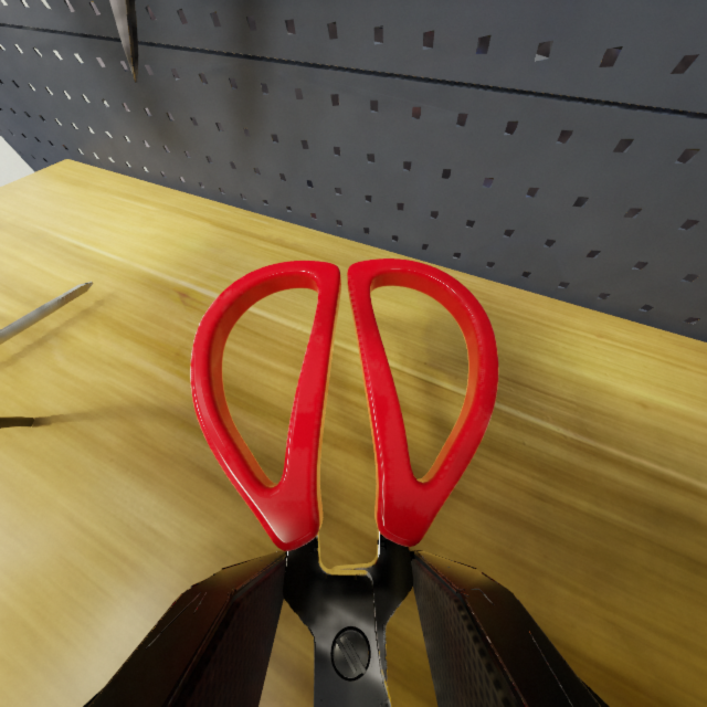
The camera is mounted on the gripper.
Question: At what distance from the camera does the surface at x=263, y=19 appear? Round it.
Answer: Approximately 13 cm.

Question: does the surface at x=221, y=232 sit closer to the lens than the surface at x=351, y=382 does
Reply YES or NO.
Answer: NO

Question: How much depth separates the surface at x=513, y=569 from the surface at x=413, y=337? Round it.
Answer: That's about 6 cm.

Question: Please tell me the depth of the surface at x=28, y=451 as seen from the camera. Round it.
Answer: 12 cm or so.

